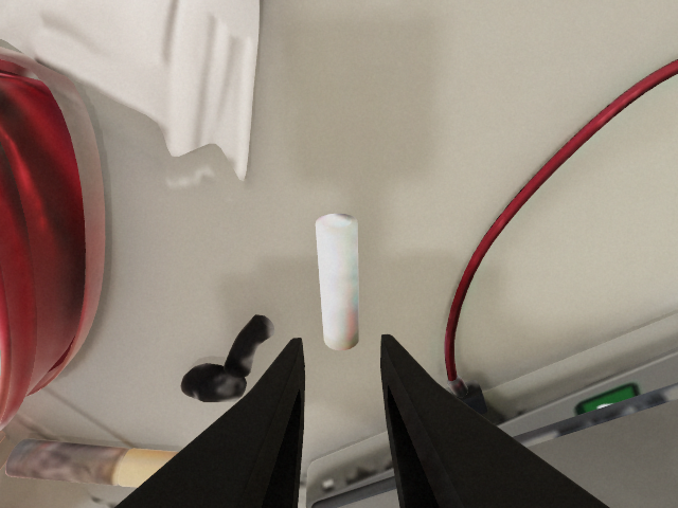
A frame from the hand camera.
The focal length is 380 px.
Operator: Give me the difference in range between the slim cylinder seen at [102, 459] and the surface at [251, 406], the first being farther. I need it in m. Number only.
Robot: 0.101
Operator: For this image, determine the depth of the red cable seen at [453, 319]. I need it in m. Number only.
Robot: 0.147
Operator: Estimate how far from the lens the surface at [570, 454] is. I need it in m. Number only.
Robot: 0.144
